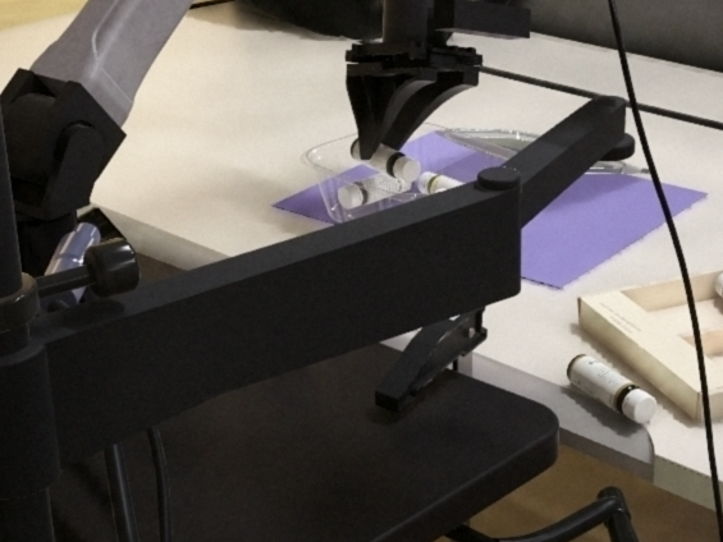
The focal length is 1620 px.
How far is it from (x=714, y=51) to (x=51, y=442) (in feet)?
4.31

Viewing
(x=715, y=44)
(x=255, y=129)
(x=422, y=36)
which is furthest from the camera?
(x=715, y=44)

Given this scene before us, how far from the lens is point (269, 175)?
1.63m

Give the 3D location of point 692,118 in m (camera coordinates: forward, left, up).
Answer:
(1.748, -0.357, 0.165)

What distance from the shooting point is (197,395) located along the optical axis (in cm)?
79.6

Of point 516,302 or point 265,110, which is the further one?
point 265,110

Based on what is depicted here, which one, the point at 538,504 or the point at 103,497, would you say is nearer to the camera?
the point at 103,497

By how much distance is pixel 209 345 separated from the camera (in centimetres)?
79.0

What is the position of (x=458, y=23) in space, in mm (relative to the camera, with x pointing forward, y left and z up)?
(1339, -80, 204)

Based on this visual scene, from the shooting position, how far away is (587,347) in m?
1.26

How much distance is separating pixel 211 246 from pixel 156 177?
0.644 ft

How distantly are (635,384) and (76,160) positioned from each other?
424 millimetres

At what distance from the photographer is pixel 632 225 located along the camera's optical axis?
1469 millimetres

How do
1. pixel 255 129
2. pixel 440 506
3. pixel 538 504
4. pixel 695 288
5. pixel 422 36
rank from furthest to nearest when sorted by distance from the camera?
pixel 538 504 > pixel 255 129 > pixel 422 36 > pixel 695 288 > pixel 440 506

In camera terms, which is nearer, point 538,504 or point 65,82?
point 65,82

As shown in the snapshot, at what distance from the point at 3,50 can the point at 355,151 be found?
2.525ft

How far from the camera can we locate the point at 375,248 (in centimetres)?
82.9

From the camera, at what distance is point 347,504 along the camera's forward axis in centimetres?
98.2

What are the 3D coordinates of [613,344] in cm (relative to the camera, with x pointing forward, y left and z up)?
(124.1, -19.3, -5.6)

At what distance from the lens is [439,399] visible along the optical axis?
3.613 feet

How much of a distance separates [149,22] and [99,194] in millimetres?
448

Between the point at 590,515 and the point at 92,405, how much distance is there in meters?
0.42

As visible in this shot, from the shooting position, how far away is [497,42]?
202.8 centimetres
